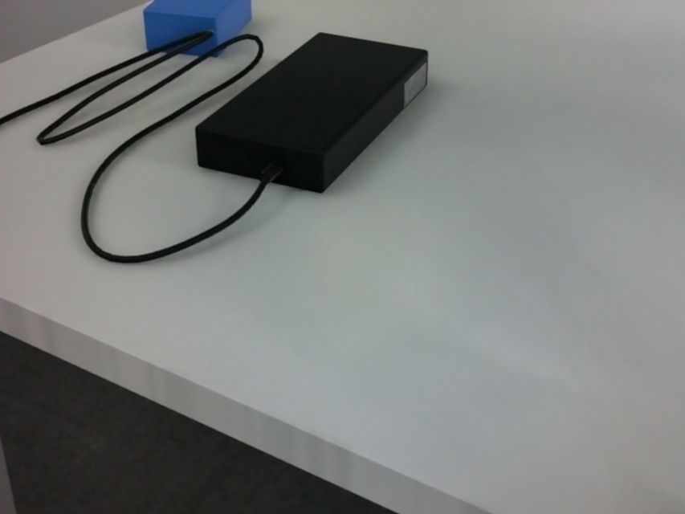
Could you check which is nearer to the camera, the spot at pixel 571,206 or the spot at pixel 528,378? -> the spot at pixel 528,378
Quick check: how far is the spot at pixel 69,55 from the spot at pixel 555,182? (in cm) -> approx. 40.7 cm
The spot at pixel 132,399 is how far from the camera? (in cm) -> approx. 170.0 cm
From the camera, how far is the laptop charger near 317,102? (in cm) -> approx. 73.5 cm
Which is nearer to the camera, would you say: the spot at pixel 208,356 or the spot at pixel 69,55? -> the spot at pixel 208,356
Which object has the greater depth, the spot at pixel 638,405 or the spot at pixel 555,182? -> the spot at pixel 555,182
What distance is there between the laptop charger near 317,102 and the spot at pixel 132,399? (in cm) -> approx. 105.9 cm
